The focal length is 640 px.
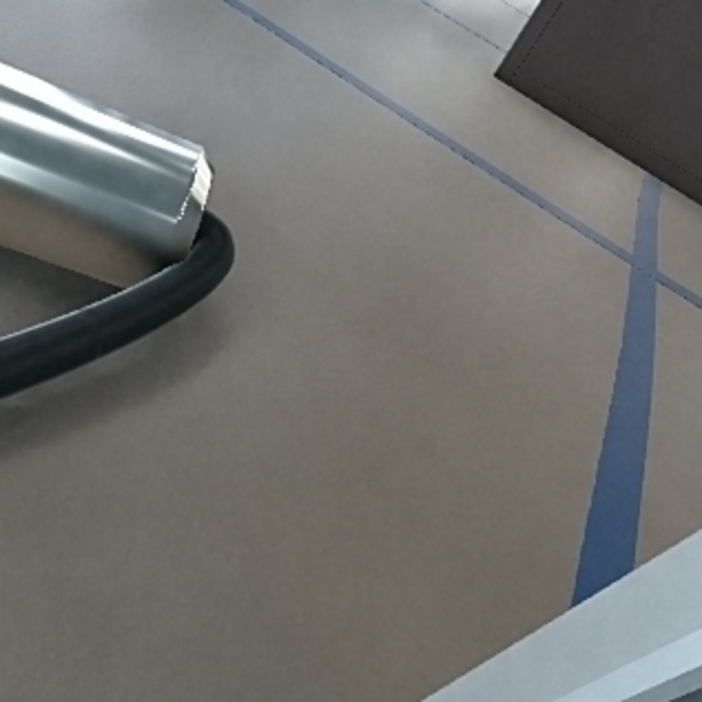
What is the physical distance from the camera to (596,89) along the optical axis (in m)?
0.362

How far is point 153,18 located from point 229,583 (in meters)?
0.196

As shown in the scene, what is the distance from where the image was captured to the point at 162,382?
0.097 m

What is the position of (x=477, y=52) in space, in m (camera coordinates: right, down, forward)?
(0.072, -0.181, 0.411)

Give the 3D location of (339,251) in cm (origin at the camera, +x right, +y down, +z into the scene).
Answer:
(-0.4, -2.3, 15.4)

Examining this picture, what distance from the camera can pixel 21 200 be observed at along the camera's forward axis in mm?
85

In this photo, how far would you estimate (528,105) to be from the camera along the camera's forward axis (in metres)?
0.364

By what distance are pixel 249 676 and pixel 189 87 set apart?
162mm

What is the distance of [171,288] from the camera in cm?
9.0

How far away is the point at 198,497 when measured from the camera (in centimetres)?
8.5

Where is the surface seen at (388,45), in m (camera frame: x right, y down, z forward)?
(0.015, -0.149, 0.323)

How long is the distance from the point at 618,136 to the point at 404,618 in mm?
343

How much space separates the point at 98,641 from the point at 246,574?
0.021 meters

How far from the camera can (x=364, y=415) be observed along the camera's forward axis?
11.5 cm

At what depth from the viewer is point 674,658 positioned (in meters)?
0.039

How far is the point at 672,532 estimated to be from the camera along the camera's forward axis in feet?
0.443
